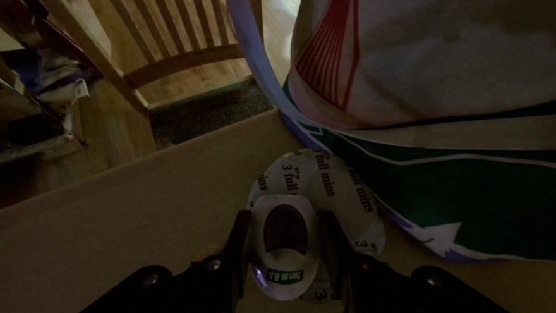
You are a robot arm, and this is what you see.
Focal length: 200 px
Looking at this photo, what's the depth of the white egg-shaped container located at [271, 261]? [millimetres]

95 mm.

Is point [122, 285] farther from the camera than the chair located at [219, 99], or is it the other way around?

The chair located at [219, 99].

what is the distance from camera to point [152, 151] minus the distance to point [500, 149]
[millimetres]

997 mm.

which is nearer, point [273, 176] or point [388, 47]

Point [388, 47].

i need the depth for point [406, 253]
[millimetres]

209 mm.

Tell me the distance from the viewpoint to point [95, 148]. [millimetres]

1059 mm.

how far away is the chair located at [219, 99] from point [388, 47]
[millimetres]

644 mm.

